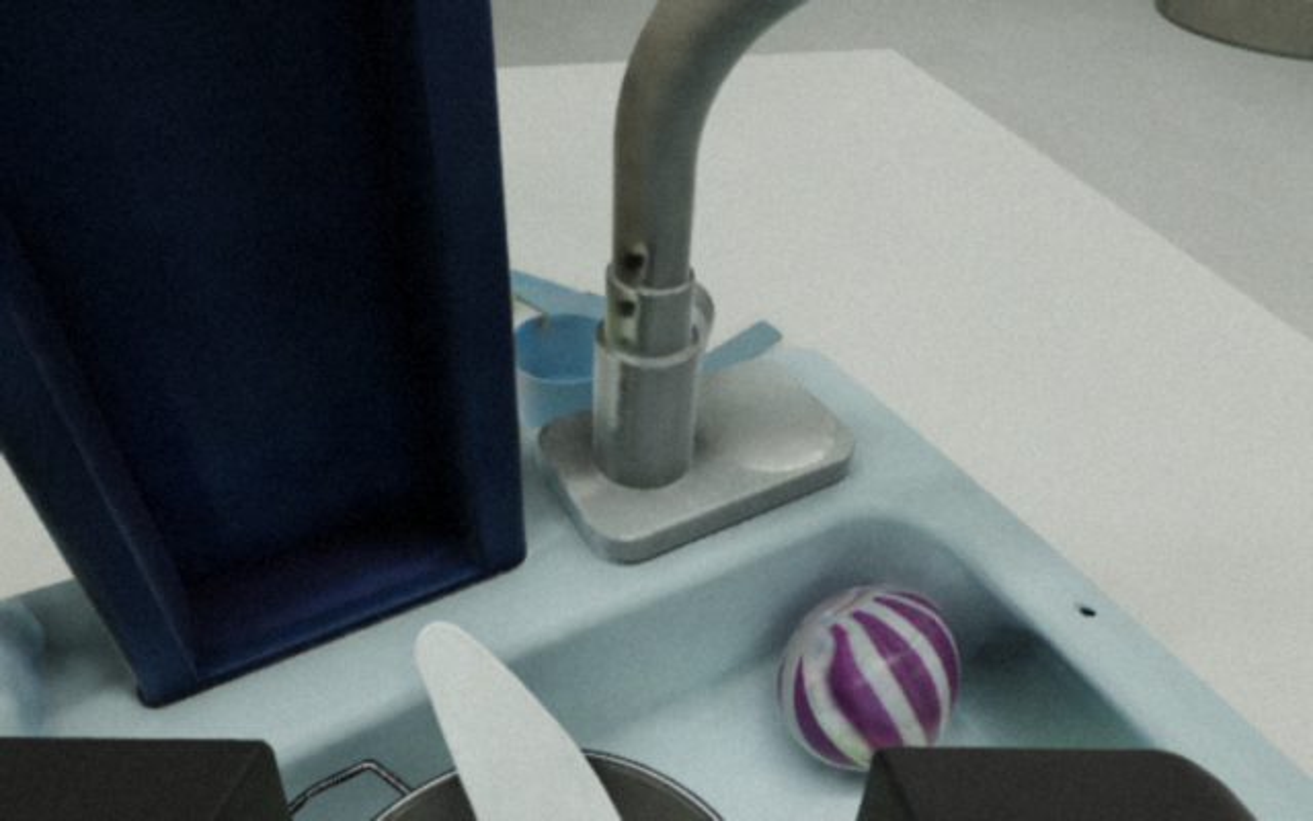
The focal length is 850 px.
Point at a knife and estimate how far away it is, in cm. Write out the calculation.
Location: (491, 762)
Opposite edges: (455, 763), (545, 709)
Size in pixels = √((545 - 455)² + (763 - 709)²) = 105 px
Real size ≈ 2.0 cm
Distance = focal length × real size / size in pixels = 850 × 2.0 / 105 = 16.2 cm
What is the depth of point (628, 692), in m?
0.238
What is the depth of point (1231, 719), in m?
0.201
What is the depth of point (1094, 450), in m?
0.430
